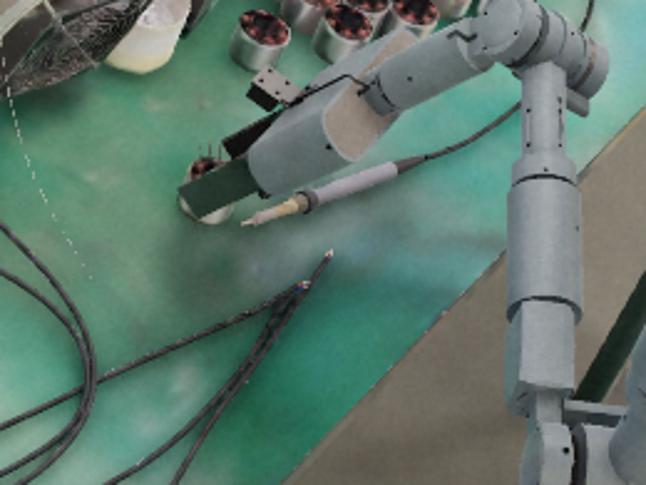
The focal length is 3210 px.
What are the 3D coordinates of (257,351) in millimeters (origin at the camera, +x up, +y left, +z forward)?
(-83, 50, 2445)

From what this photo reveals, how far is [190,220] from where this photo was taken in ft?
8.307

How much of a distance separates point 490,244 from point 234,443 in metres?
0.359

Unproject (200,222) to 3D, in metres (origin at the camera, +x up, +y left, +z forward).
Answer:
(0.016, 0.097, 2.531)

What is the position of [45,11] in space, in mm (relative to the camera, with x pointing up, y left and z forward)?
(177, 212, 2452)

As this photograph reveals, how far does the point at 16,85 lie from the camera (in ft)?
8.249

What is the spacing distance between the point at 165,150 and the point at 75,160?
82 millimetres

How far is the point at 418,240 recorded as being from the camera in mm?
2607

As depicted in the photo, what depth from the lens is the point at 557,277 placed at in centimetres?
222.1

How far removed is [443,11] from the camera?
2.818 m

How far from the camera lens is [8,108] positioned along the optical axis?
100.56 inches

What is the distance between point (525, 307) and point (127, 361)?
344 millimetres

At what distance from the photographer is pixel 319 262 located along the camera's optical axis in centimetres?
254.7

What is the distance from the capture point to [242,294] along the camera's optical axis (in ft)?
8.173

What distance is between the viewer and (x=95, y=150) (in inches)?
100.52
